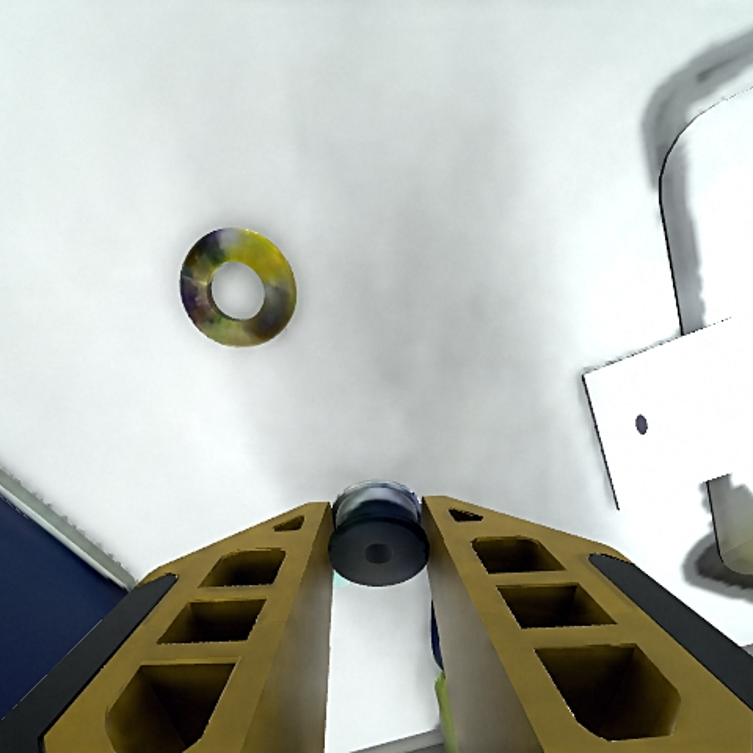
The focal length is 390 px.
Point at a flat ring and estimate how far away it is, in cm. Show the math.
Pixel: (275, 312)
Opposite edges: (210, 233), (264, 343)
Span in the image = sqrt((264 - 210)^2 + (343 - 233)^2) = 123 px
Real span ≈ 3.6 cm
Depth = focal length * real span / span in the image = 390 * 3.6 / 123 = 11.4 cm
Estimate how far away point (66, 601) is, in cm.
16.2
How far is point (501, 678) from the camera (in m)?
0.042
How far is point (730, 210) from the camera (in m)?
0.115
